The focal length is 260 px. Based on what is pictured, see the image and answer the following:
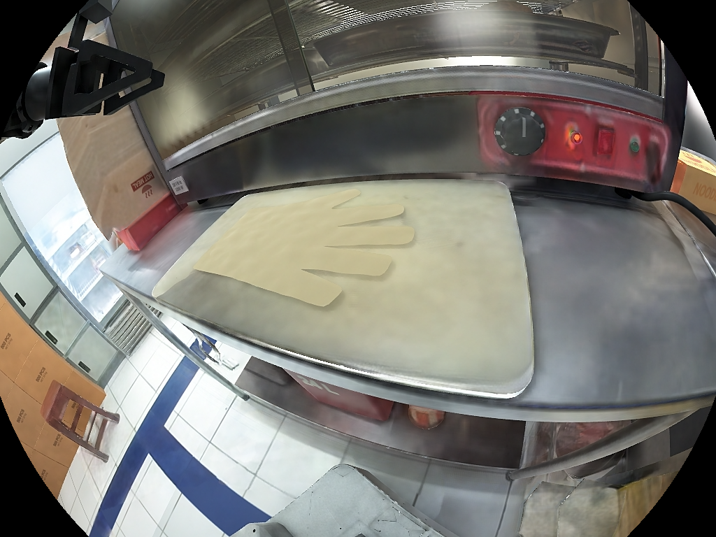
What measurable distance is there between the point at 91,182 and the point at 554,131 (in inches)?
28.78

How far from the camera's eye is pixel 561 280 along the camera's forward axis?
6.15 inches

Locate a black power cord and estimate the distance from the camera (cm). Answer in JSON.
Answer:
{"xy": [641, 197], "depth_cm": 16.5}

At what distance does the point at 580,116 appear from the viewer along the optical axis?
0.514ft

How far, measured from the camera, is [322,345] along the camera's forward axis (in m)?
0.159

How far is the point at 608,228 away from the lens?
17.6 cm

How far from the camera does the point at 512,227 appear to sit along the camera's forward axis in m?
0.193

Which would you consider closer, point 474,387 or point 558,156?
point 474,387

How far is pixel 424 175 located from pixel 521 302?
241 millimetres

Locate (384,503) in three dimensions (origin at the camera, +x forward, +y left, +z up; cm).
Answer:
(46.3, -6.5, -58.1)

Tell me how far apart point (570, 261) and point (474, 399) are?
142 millimetres

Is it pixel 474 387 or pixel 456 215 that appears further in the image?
pixel 456 215

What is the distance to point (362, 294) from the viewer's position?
182 millimetres

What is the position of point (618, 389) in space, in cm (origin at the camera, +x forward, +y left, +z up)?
(8.7, -15.3, -7.1)

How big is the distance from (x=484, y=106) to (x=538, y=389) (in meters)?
0.242

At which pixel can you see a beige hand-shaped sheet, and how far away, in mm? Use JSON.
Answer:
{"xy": [292, 247], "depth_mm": 240}

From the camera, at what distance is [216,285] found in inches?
9.26

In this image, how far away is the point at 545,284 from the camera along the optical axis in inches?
6.24
